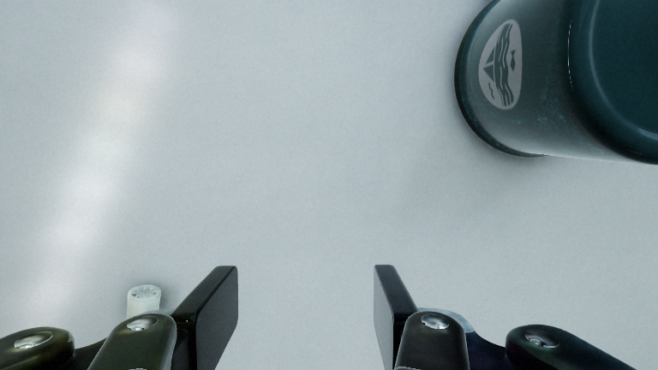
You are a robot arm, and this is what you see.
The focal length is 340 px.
Need to know if point (x=111, y=324) is further from the camera than point (x=168, y=1).
Answer:
Yes.
Depth estimate for point (x=76, y=212), please. Round it.
Answer:
~22 centimetres.
Tell me: point (x=43, y=219) or point (x=185, y=332), which is nearer the camera?
Answer:
Point (x=185, y=332).
distance camera point (x=556, y=289)
Round it.
Answer:
~24 centimetres.
